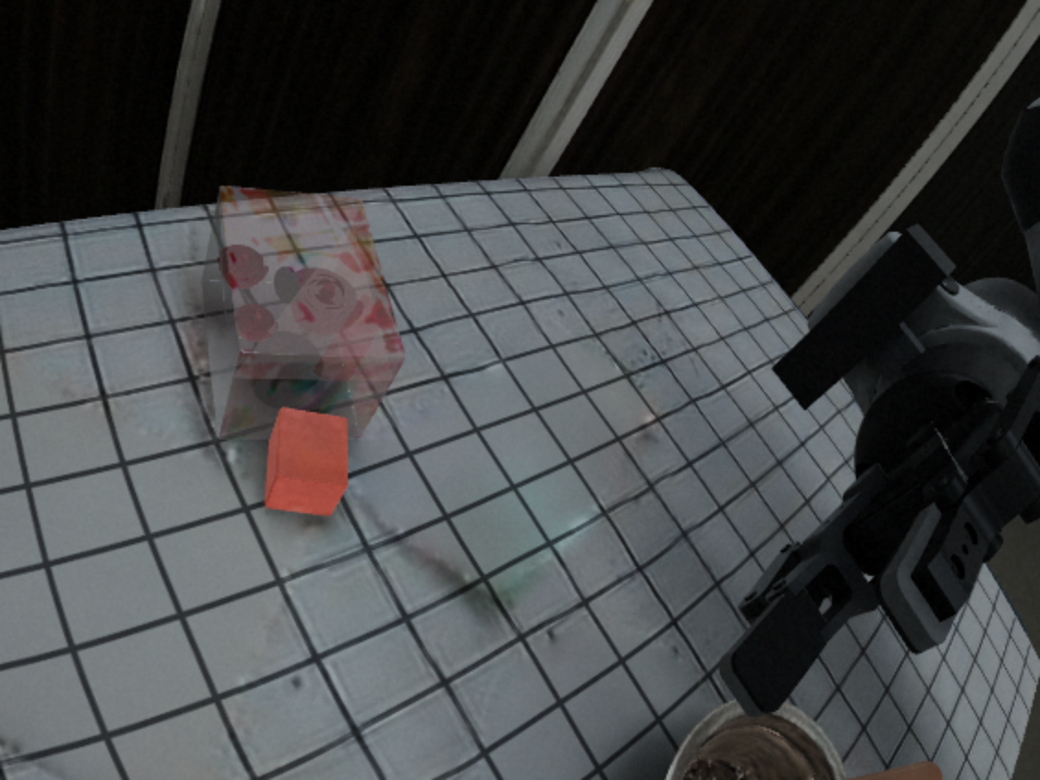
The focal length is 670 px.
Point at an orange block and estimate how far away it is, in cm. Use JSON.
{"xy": [321, 451], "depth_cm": 29.4}
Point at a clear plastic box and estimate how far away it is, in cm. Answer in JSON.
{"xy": [323, 304], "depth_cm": 30.1}
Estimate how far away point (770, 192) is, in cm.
85.3
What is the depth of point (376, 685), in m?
0.259
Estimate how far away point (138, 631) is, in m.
0.237
